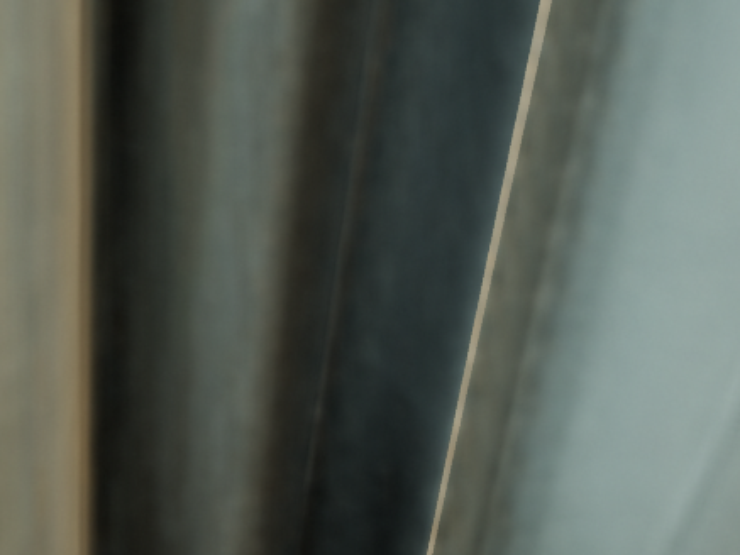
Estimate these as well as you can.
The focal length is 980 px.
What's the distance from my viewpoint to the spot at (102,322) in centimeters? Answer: The depth is 25.7 cm.
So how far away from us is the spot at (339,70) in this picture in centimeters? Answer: About 24.1 cm from the camera.
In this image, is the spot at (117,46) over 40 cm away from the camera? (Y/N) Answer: N
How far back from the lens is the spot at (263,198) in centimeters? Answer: Estimated at 23.0 cm.
